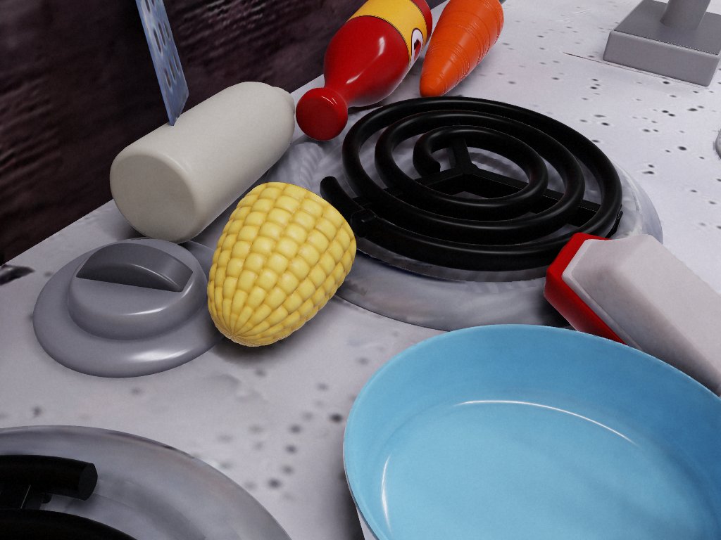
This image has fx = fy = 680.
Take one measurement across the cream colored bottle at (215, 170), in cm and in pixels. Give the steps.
Physical size: about 3.1 cm
Edges: (181, 114), (234, 201)
Apparent size = sqrt((234 - 181)^2 + (201 - 114)^2) = 102 px
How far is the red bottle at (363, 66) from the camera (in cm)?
27.2
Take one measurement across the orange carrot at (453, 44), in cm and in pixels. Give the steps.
Physical size: about 2.7 cm
Edges: (432, 35), (484, 57)
Apparent size = sqrt((484 - 432)^2 + (57 - 35)^2) = 56 px
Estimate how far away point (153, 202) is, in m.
0.193
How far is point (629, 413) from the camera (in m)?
0.157
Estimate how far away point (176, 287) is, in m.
0.178
